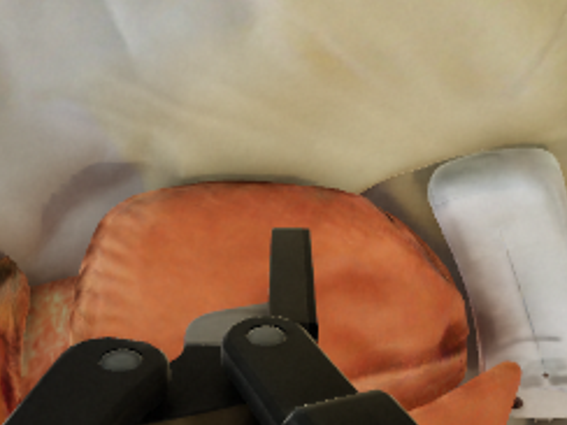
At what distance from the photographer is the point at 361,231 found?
1.036ft

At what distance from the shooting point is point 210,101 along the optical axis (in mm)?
282

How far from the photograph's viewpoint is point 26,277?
1.160ft

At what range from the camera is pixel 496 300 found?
35.2cm

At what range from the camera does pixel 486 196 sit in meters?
0.314

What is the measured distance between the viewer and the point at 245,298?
30.6cm

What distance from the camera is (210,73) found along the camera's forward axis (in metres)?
0.272

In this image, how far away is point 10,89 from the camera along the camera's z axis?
0.272 m

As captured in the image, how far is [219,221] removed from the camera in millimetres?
302
